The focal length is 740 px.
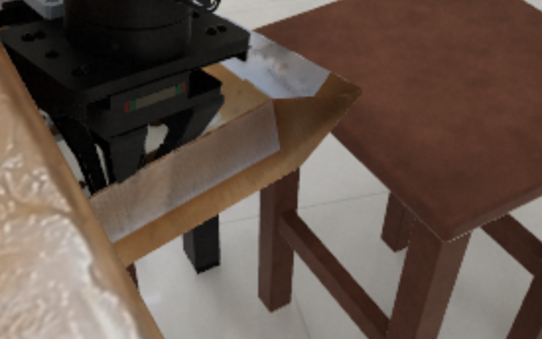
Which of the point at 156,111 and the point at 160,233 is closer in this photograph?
the point at 156,111

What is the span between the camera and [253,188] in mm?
405

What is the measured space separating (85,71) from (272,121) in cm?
11.5

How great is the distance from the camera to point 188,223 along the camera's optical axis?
15.34 inches

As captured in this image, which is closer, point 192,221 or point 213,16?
point 213,16

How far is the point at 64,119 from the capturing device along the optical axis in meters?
0.357

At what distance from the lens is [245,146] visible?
15.16 inches

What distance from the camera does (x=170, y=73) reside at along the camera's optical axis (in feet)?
1.063

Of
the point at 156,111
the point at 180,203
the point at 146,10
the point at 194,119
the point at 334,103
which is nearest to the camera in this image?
the point at 146,10

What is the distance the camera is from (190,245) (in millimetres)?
1077

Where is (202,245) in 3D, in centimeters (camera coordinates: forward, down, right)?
(107.0, 11.0, -10.0)

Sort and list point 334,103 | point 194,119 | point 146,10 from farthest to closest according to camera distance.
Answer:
point 334,103 > point 194,119 > point 146,10

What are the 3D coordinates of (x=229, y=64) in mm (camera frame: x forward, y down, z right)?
(492, -69, -28)

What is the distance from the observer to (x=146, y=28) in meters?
0.309

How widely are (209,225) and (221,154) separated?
0.682 meters

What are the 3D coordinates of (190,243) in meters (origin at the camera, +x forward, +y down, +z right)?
(1.073, 0.108, -0.118)

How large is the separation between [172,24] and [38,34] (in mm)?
61

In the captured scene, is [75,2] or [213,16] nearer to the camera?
[75,2]

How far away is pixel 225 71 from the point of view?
491mm

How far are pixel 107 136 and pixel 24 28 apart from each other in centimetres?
6.5

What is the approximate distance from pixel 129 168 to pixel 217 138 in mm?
51

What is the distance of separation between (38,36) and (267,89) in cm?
17.1

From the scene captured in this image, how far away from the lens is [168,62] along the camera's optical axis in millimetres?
321
